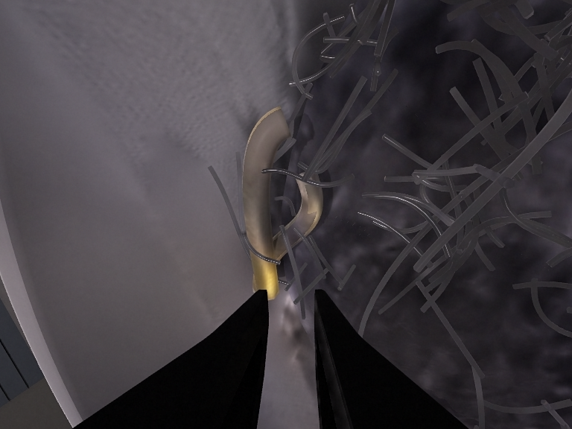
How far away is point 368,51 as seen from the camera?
9.9 centimetres

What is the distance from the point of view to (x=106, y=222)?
9.2 centimetres

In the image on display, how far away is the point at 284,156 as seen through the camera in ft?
0.452

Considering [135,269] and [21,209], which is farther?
[135,269]

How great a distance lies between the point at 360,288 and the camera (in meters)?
0.139

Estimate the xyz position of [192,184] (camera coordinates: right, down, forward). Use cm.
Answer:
(-3.5, -1.1, 10.8)

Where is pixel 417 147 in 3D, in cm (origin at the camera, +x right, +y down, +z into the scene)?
(5.1, -2.6, 10.4)

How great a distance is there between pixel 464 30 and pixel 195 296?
14.3 centimetres

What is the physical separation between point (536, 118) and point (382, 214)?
6.1cm

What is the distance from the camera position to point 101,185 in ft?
0.281

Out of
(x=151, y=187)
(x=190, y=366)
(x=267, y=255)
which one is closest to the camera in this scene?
(x=190, y=366)

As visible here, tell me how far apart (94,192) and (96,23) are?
44 mm

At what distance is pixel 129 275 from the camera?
0.342ft

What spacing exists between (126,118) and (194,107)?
0.020 metres

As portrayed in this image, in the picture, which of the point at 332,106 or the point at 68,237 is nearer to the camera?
the point at 68,237

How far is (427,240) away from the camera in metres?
0.114

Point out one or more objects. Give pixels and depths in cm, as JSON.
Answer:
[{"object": "curved yellow-beige tubes", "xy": [256, 223], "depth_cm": 11.8}]

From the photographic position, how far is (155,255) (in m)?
0.109
